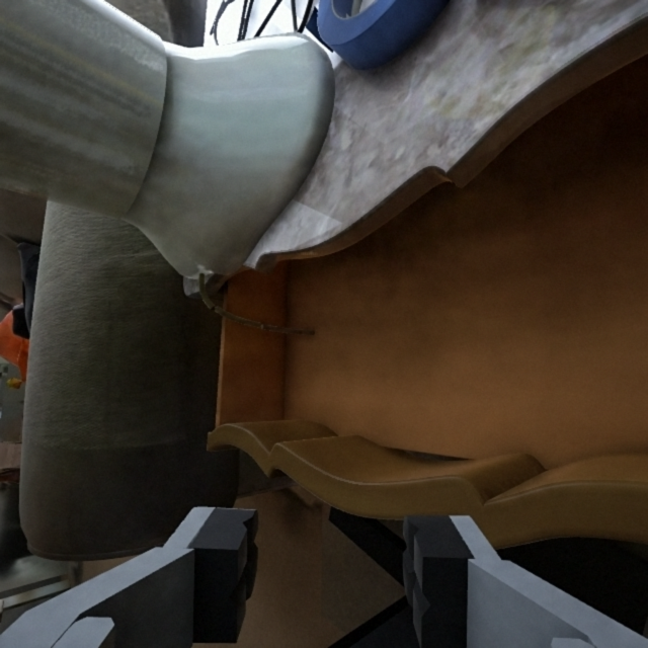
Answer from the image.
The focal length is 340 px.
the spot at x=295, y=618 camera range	38.4 inches
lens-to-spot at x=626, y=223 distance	8.1 inches
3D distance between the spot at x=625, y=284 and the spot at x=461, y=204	5.2 inches
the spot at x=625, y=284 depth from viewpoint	7.9 inches
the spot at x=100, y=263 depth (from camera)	16.0 inches
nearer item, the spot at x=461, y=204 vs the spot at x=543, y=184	the spot at x=543, y=184
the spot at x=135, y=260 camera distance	16.3 inches
